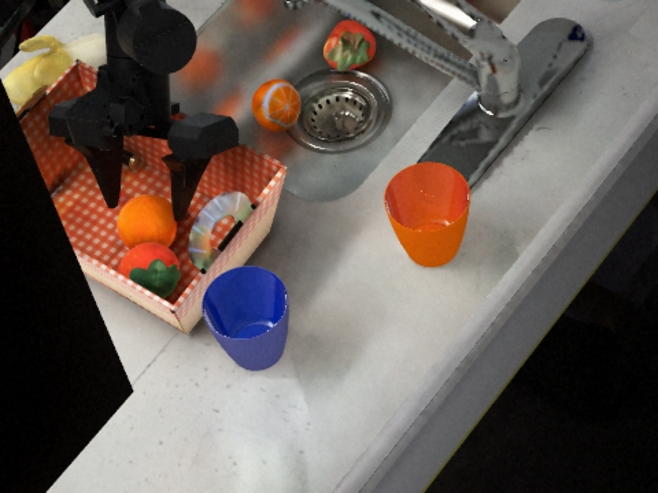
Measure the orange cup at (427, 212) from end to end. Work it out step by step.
Actual size ~ 9.7 cm
Endpoints: (427, 163), (427, 267)
Size in pixels = 267 - 163 = 104 px
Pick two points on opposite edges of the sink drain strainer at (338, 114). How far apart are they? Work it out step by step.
Actual size ~ 8.0 cm
Endpoints: (301, 122), (372, 108)
Size in pixels = sqrt((372 - 301)**2 + (122 - 108)**2) = 72 px
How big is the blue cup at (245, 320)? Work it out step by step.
Actual size ~ 9.4 cm
Endpoints: (245, 265), (245, 368)
Size in pixels = 368 - 265 = 103 px
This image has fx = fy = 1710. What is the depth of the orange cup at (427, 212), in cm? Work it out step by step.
Depth = focal length * actual size / size in pixels = 1710 * 9.7 / 104 = 159.5 cm
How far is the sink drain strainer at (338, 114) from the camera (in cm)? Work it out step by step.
Depth = focal length * actual size / size in pixels = 1710 * 8.0 / 72 = 190.0 cm
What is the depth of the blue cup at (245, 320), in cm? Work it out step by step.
Depth = focal length * actual size / size in pixels = 1710 * 9.4 / 103 = 156.1 cm
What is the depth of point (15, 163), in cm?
79.9
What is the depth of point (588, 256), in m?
1.534
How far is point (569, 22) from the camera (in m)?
1.715
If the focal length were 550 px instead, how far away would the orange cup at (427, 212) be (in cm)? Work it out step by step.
Depth = focal length * actual size / size in pixels = 550 * 9.7 / 104 = 51.3 cm
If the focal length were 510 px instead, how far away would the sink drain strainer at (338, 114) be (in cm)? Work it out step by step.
Depth = focal length * actual size / size in pixels = 510 * 8.0 / 72 = 56.7 cm
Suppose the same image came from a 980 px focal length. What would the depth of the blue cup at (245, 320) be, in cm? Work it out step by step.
Depth = focal length * actual size / size in pixels = 980 * 9.4 / 103 = 89.4 cm
